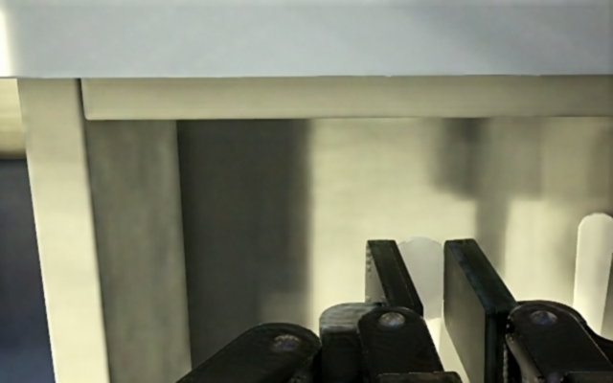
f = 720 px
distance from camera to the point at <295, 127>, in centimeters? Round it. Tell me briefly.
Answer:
I'd estimate 24 centimetres.
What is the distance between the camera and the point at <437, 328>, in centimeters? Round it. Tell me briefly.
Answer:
Approximately 17 centimetres.
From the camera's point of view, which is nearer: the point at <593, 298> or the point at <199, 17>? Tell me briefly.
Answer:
Pretty sure it's the point at <199, 17>.
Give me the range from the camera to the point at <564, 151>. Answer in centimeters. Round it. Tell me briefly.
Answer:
24 centimetres.
